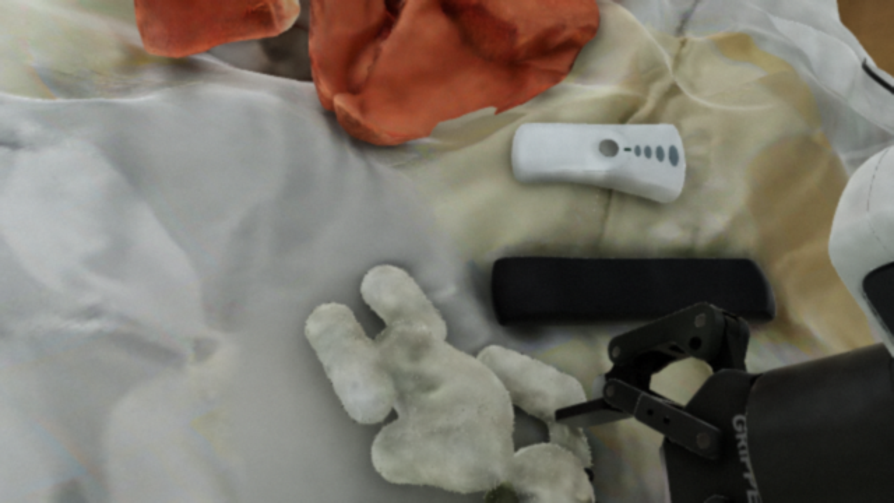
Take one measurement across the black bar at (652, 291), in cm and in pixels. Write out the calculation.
Physical size ≈ 20.9 cm
Edge pixels: (490, 291), (772, 291)
Apparent size = 772 - 490 = 282 px
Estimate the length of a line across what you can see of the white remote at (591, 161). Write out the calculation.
Physical size ≈ 13.2 cm
Edge pixels: (511, 161), (684, 163)
Apparent size = √((684 - 511)² + (163 - 161)²) = 173 px
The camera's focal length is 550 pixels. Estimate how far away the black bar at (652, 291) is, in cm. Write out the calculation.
Distance from the camera = focal length · physical size / apparent size = 550 · 20.9 / 282 = 40.8 cm
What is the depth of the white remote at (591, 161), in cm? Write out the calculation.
Distance from the camera = focal length · physical size / apparent size = 550 · 13.2 / 173 = 42.0 cm
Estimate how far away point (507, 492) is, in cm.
28.3
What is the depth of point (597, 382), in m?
0.28
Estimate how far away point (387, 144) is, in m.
0.44
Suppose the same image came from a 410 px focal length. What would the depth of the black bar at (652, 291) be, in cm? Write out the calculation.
Distance from the camera = focal length · physical size / apparent size = 410 · 20.9 / 282 = 30.4 cm
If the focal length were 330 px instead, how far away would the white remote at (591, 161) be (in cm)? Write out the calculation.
Distance from the camera = focal length · physical size / apparent size = 330 · 13.2 / 173 = 25.2 cm
